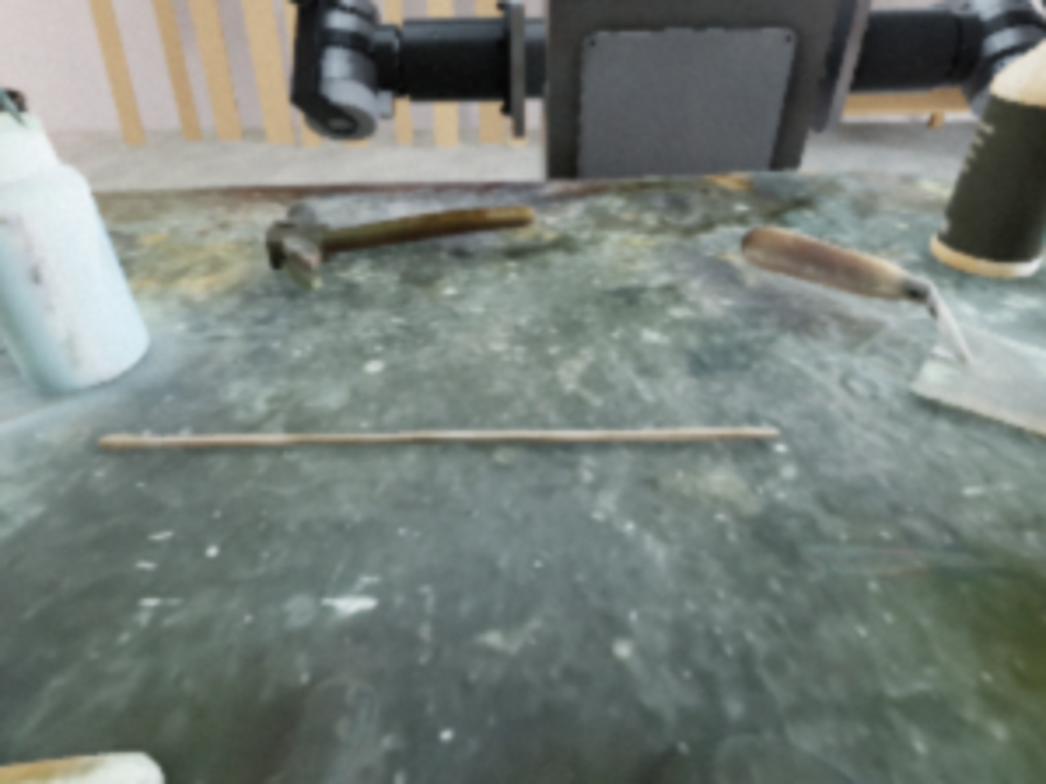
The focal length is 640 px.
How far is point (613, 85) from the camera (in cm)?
69.4
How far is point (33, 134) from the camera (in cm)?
32.4
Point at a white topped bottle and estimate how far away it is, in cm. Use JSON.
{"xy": [1009, 166], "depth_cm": 43.3}
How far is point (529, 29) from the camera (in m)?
0.722
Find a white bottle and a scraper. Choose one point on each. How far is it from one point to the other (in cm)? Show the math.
White bottle: at (50, 236), depth ~ 33.3 cm
Scraper: at (970, 379), depth ~ 36.7 cm
Gap in the image plane ~ 51.0 cm
Depth gap = 36.7 - 33.3 = 3.4 cm
Straight-line distance = sqrt(gap in the image plane**2 + depth gap**2) = sqrt(51.0**2 + 3.4**2) = 51.1 cm
